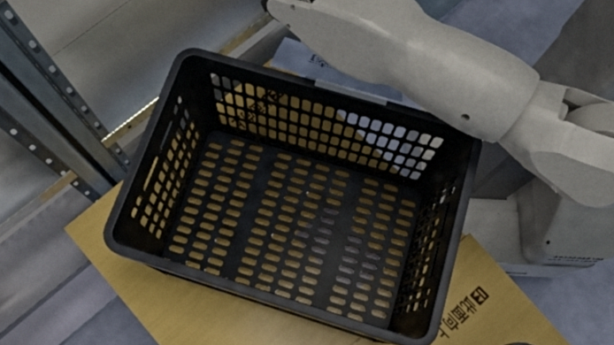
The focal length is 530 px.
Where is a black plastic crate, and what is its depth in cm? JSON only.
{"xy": [410, 331], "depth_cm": 77.2}
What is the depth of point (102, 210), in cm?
101.9
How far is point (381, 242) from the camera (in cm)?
97.1
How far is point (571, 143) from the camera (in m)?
0.592
